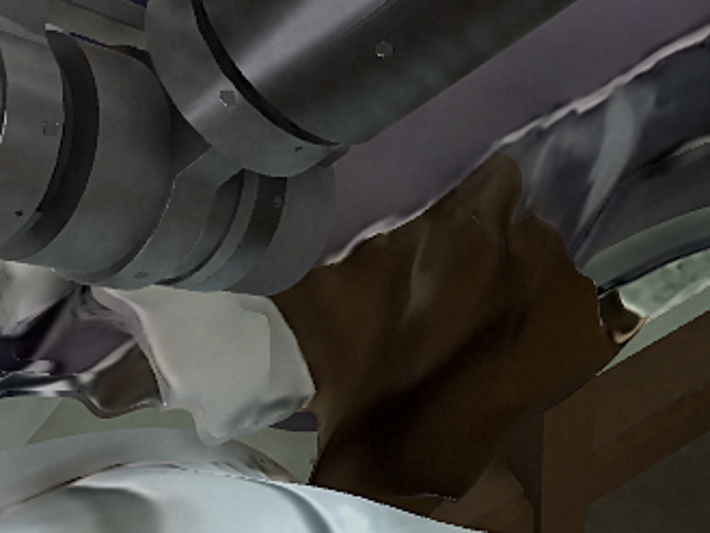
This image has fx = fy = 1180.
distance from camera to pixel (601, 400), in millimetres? I'd estimate 1439 mm.
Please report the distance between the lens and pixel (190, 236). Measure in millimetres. 421 mm, roughly.
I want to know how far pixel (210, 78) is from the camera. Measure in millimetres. 367 mm from the camera.
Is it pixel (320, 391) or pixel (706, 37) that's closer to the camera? Pixel (320, 391), it seems.
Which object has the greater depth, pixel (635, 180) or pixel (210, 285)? That's pixel (635, 180).
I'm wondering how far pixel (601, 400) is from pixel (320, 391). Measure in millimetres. Around 841 mm, point to point.
